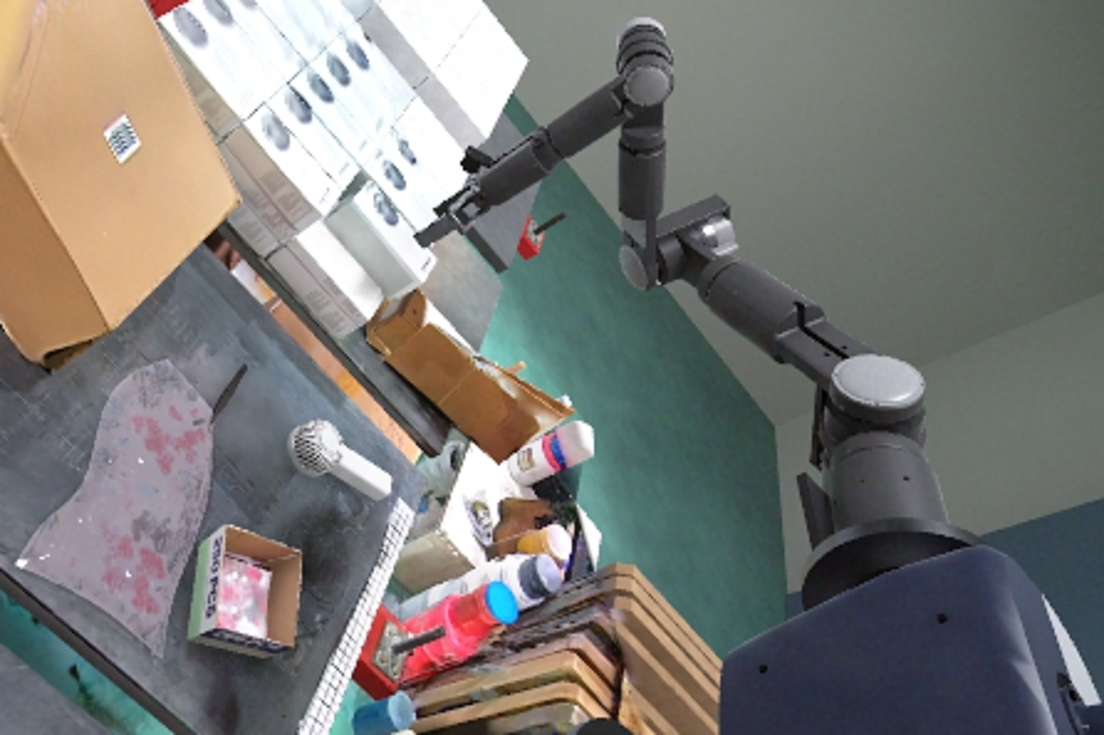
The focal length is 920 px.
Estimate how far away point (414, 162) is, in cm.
132.3
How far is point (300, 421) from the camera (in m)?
1.078
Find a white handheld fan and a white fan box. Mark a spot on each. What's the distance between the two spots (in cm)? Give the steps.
White handheld fan: pixel (315, 449), depth ≈ 103.9 cm
White fan box: pixel (293, 169), depth ≈ 109.6 cm
Difference across the image ≈ 32.7 cm
Depth difference = 109.6 - 103.9 = 5.7 cm
Distance = √(difference across the image² + depth difference²) = √(32.7² + 5.7²) = 33.2 cm
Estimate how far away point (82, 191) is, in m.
0.795
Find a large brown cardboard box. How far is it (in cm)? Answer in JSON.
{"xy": [8, 171], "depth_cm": 73.5}
